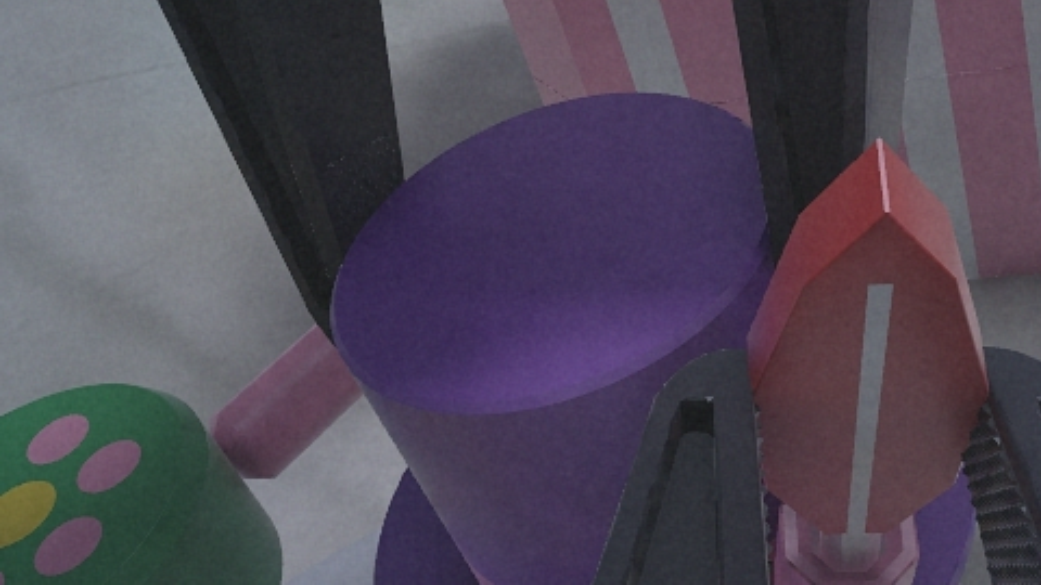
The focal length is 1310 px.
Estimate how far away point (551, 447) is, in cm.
12.1
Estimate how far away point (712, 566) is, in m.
0.083
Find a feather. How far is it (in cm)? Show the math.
Position in the image: (907, 369)
Edges: (748, 372), (982, 339)
Apparent span = √((982 − 748)² + (372 − 339)²) = 236 px
Physical span ≈ 1.7 cm
Depth = focal length × physical span / apparent span = 1310 × 1.7 / 236 = 9.4 cm
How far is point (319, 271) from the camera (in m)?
0.149
